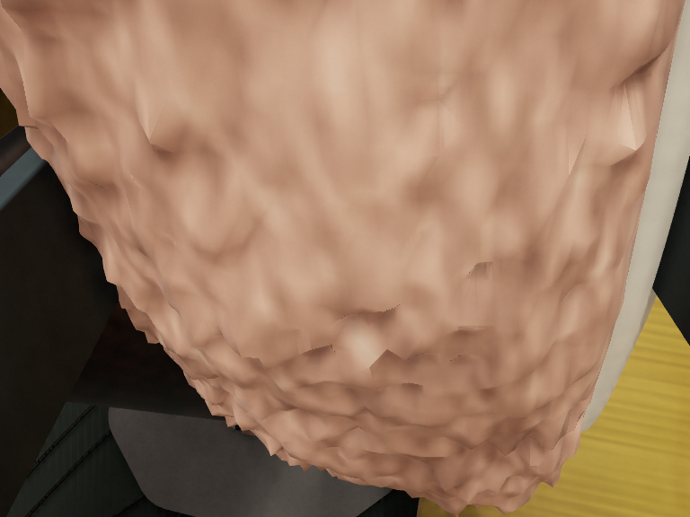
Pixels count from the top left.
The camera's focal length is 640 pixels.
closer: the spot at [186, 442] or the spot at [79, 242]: the spot at [79, 242]
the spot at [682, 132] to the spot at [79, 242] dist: 6 centimetres
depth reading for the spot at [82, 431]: 104 centimetres
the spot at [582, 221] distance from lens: 5 centimetres
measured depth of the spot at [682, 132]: 6 centimetres
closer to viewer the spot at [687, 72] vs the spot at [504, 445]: the spot at [687, 72]
